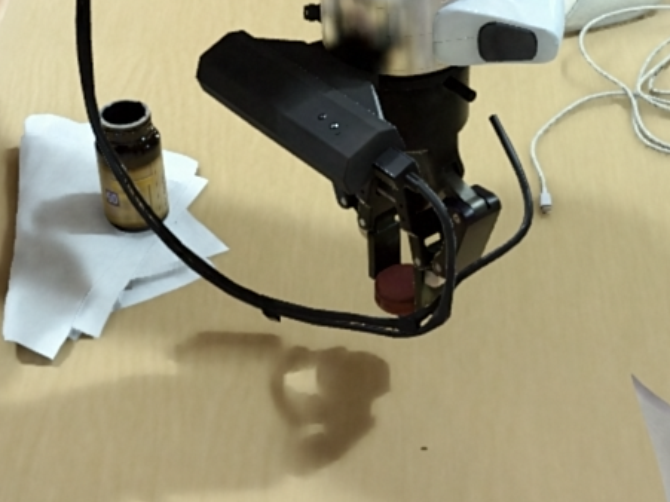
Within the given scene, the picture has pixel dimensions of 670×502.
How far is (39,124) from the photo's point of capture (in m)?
1.241

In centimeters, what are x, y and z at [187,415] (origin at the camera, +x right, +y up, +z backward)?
(-9.1, -10.2, -103.0)

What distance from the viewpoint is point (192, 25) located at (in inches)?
55.22

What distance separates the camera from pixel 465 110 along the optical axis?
3.063 ft

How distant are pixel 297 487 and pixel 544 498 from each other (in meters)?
0.144

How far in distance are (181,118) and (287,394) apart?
0.329 metres

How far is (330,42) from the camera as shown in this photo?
901 millimetres

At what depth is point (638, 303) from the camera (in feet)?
3.606

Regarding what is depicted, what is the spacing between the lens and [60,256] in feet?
3.697

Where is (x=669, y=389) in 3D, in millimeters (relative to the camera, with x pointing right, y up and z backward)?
(206, -86, -1034)

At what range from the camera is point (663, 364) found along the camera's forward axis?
105.2 cm

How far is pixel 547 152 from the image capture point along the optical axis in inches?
48.75

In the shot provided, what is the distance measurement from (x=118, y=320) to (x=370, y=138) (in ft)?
1.090

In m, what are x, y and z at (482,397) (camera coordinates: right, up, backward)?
(0.091, -0.091, -1.034)

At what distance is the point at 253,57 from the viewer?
90.2cm
